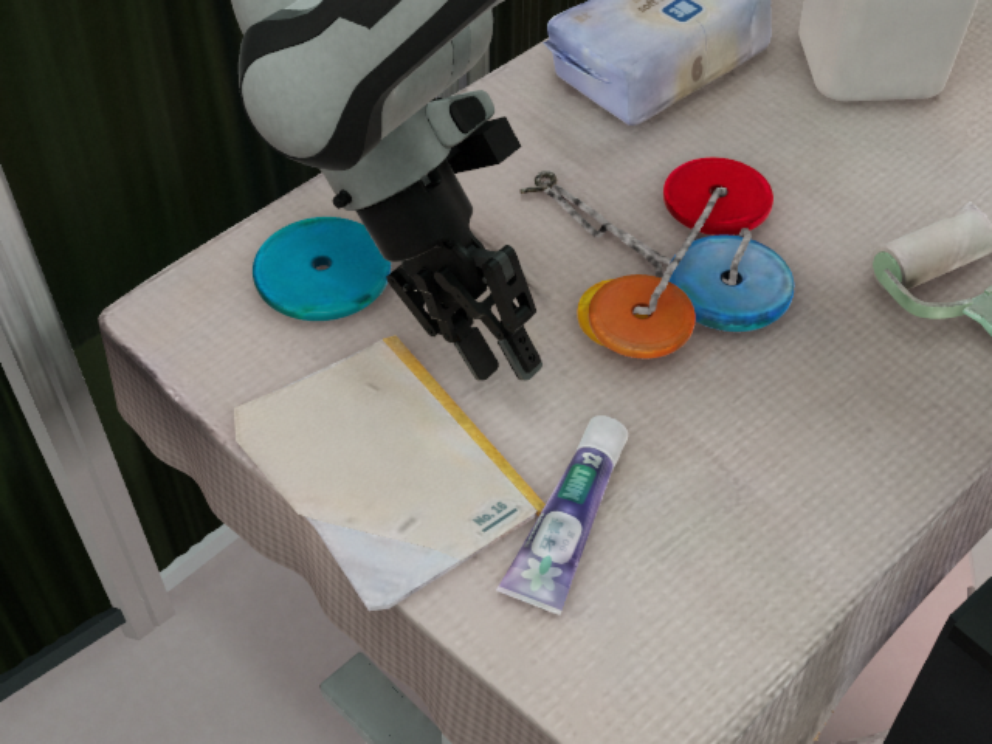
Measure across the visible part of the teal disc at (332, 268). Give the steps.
True size ≈ 11.7 cm
Edges: (253, 268), (390, 268)
Size in the image = 390 - 253 = 137 px
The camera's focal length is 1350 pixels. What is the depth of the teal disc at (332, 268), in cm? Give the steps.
Distance = focal length * true size / size in the image = 1350 * 11.7 / 137 = 115.3 cm
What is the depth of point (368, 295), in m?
1.136
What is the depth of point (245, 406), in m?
1.065
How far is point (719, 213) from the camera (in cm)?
119.9
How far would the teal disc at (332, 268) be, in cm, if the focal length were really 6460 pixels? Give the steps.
Distance = focal length * true size / size in the image = 6460 * 11.7 / 137 = 551.7 cm
